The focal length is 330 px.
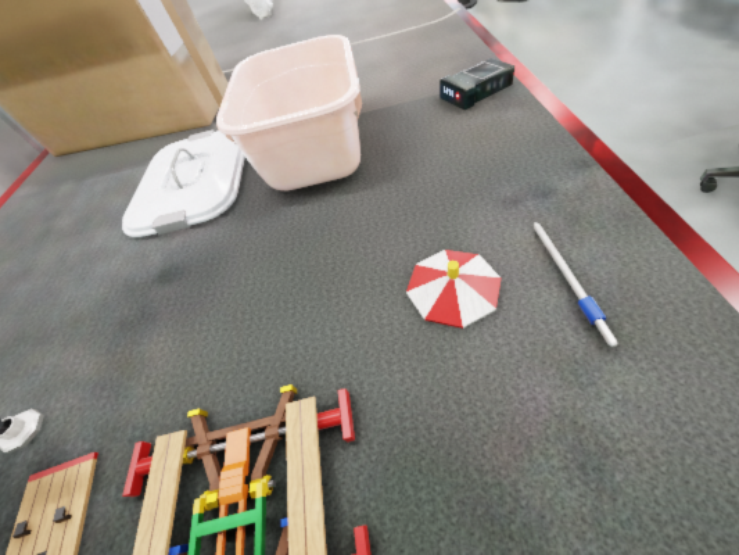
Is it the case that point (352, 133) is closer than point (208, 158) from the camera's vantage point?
Yes

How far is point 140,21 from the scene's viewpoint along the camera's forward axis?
26.77 inches

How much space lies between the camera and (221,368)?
41.9 centimetres

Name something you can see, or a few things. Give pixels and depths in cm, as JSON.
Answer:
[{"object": "table", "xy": [49, 509], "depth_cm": 35.6}, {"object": "bench", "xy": [168, 469], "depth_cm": 33.5}, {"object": "white lid", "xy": [192, 193], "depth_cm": 63.4}, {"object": "pink plastic box", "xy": [283, 89], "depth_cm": 71.2}, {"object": "pole", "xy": [594, 317], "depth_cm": 34.1}]

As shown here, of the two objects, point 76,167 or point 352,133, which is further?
point 76,167

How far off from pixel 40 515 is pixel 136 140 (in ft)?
2.779

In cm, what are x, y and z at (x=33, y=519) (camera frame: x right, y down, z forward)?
(-34.4, 24.9, 35.4)

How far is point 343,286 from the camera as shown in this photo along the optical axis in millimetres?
455

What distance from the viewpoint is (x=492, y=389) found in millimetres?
334

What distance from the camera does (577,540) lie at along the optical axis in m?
0.256

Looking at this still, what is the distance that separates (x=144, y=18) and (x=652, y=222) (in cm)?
96.9

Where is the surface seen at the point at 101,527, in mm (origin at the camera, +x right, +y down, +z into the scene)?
(-266, 250, 340)

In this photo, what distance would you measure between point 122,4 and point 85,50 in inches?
5.70

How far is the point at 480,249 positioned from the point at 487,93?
415mm

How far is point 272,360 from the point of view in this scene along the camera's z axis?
410 millimetres

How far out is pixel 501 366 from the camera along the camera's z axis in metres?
0.346

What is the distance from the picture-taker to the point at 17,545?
342 millimetres

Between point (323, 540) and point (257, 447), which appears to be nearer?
point (323, 540)
